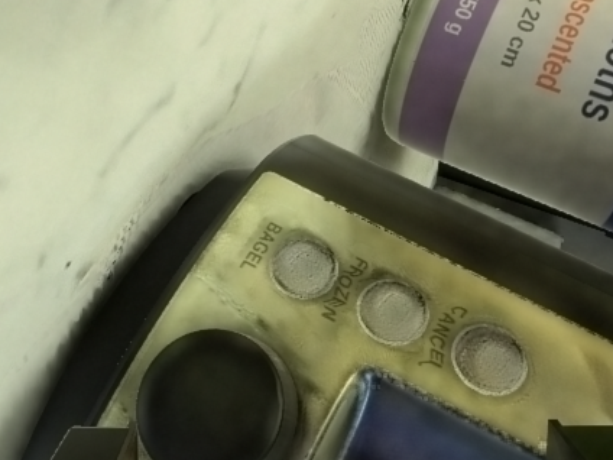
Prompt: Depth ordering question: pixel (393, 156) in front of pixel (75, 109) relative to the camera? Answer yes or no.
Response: no

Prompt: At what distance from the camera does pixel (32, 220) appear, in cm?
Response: 13.0 cm

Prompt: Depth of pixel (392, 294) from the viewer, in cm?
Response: 15.0 cm

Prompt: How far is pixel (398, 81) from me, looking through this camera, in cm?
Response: 31.5 cm

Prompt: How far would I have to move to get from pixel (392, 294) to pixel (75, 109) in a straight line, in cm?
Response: 7.0 cm

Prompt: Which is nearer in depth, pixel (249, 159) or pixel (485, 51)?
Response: pixel (249, 159)

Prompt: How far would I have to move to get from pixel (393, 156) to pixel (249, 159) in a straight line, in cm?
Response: 21.3 cm

